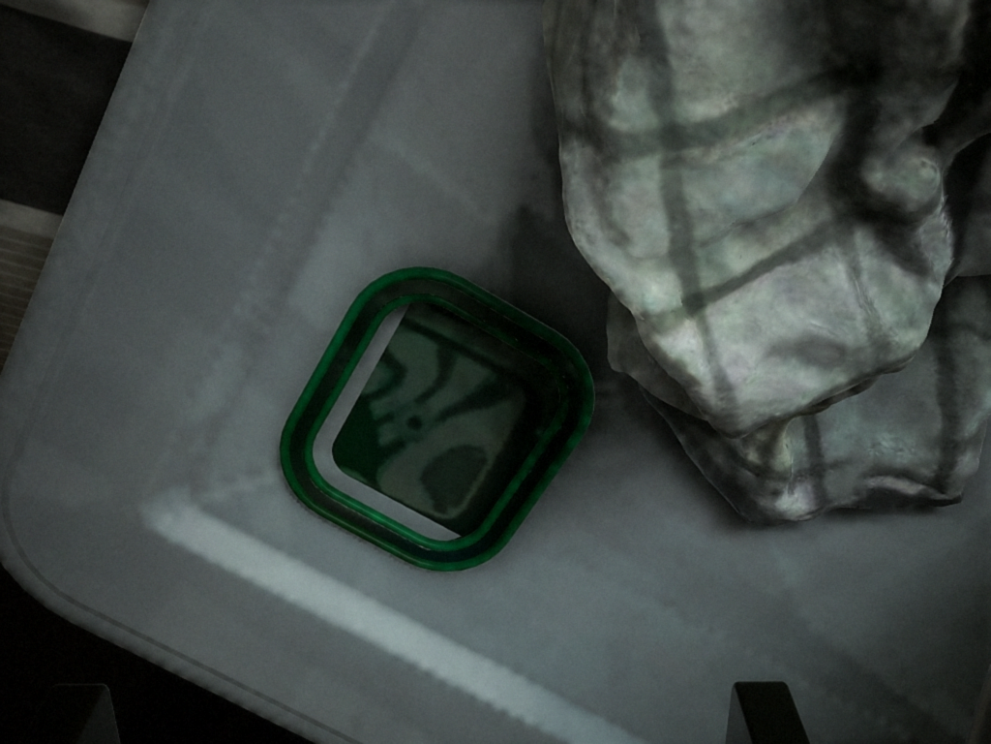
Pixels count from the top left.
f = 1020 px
The small green square near 465,427 is approximately 7.8 centimeters in width.
